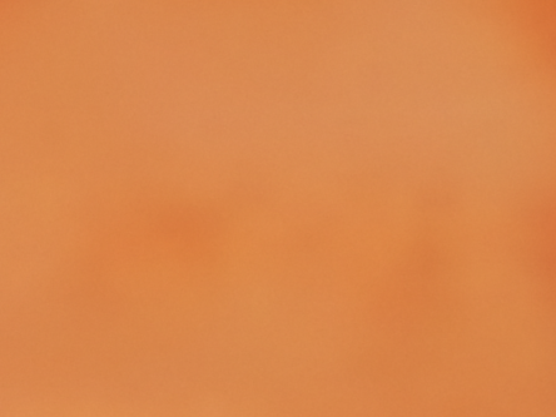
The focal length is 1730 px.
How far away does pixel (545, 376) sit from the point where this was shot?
Roughly 10.4cm
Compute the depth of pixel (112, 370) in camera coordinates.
Roughly 10.3cm
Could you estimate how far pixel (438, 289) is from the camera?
Roughly 10.6cm
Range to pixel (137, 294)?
Roughly 10.4cm
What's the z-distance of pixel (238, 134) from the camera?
Roughly 10.9cm
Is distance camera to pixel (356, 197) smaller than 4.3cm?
No
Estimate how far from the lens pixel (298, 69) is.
Roughly 11.1cm
